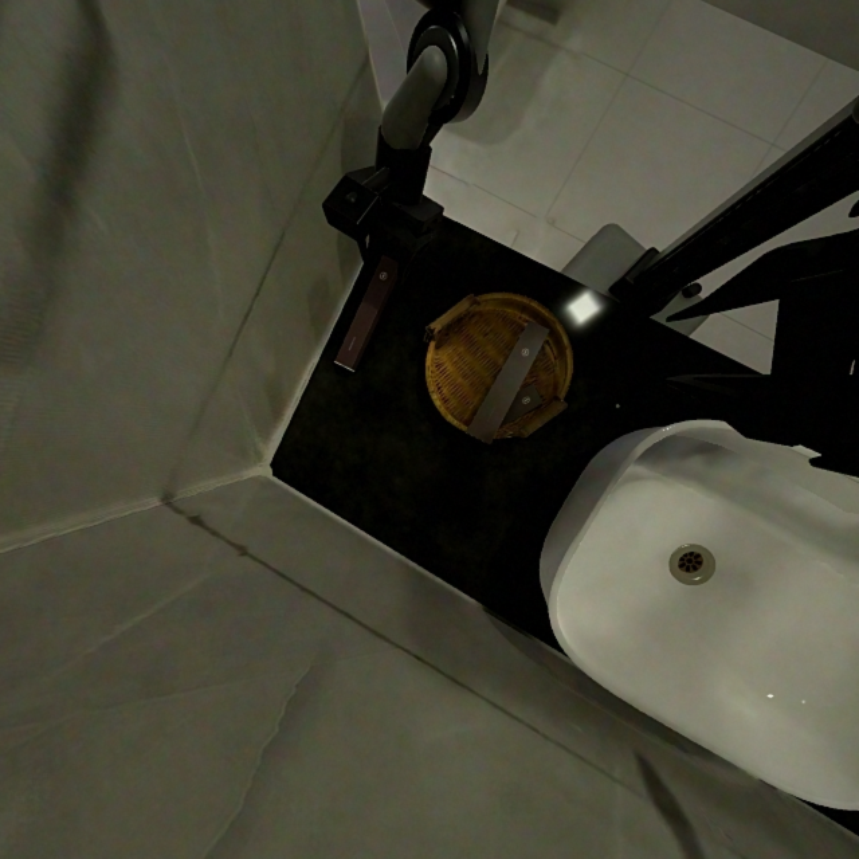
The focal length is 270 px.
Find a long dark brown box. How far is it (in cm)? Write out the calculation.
Location: (349, 357)
Edge pixels: (345, 366), (393, 259)
Apparent span = √((393 - 345)² + (366 - 259)²) = 117 px
Physical span ≈ 18.0 cm
Distance = focal length · physical span / apparent span = 270 · 18.0 / 117 = 41.5 cm
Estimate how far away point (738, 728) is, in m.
0.347
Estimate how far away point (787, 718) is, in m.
0.359
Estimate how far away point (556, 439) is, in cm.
42.5
